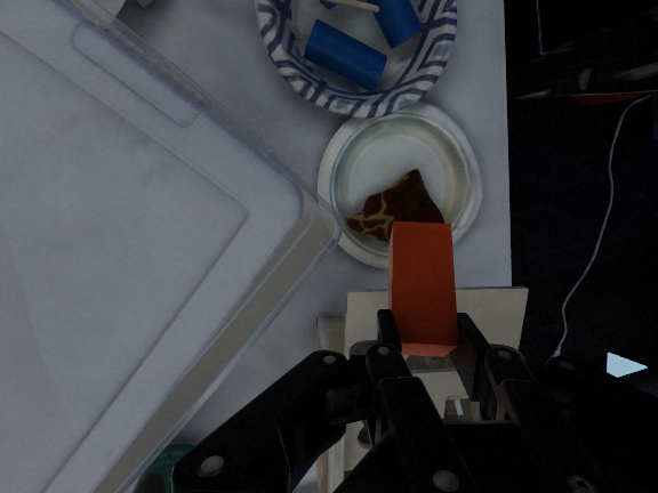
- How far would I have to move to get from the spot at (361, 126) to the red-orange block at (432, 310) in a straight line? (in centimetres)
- Approximately 19.8 cm.
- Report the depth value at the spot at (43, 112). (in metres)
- Approximately 0.187 m.
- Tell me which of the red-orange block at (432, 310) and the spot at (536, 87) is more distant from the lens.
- The spot at (536, 87).
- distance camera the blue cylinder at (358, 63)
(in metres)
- Approximately 0.278 m.
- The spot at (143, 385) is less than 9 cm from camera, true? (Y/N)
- N.
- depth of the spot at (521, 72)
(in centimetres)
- Approximately 104.2 cm.
